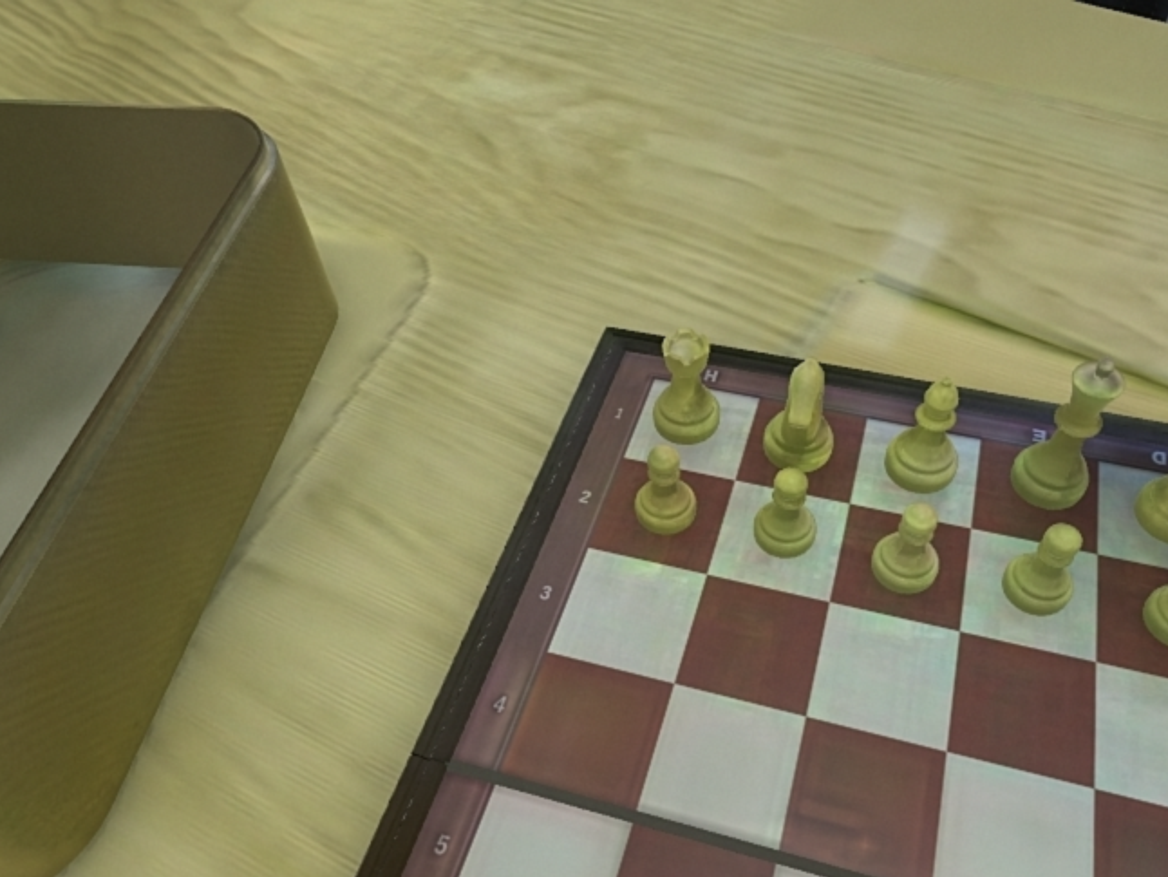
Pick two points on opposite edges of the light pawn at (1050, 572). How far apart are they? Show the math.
Actual size ≈ 1.1 cm
Endpoints: (1030, 553), (1072, 594)
Apparent size = √((1072 − 1030)² + (594 − 553)²) = 59 px
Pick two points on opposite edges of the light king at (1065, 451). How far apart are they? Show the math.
Actual size ≈ 3.4 cm
Endpoints: (1031, 504), (1118, 370)
Apparent size = √((1118 − 1031)² + (504 − 370)²) = 160 px
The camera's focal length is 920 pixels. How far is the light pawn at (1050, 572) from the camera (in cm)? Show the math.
Distance = focal length × actual size ÷ apparent size = 920 × 1.1 ÷ 59 = 17.2 cm
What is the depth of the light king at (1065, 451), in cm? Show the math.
Distance = focal length × actual size ÷ apparent size = 920 × 3.4 ÷ 160 = 19.6 cm
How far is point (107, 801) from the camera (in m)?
0.182
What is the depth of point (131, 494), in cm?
18.1
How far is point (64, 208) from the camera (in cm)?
26.6
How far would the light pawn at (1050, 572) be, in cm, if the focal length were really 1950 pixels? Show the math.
Distance = focal length × actual size ÷ apparent size = 1950 × 1.1 ÷ 59 = 36.4 cm
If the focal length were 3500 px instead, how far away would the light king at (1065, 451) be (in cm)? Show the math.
Distance = focal length × actual size ÷ apparent size = 3500 × 3.4 ÷ 160 = 74.4 cm
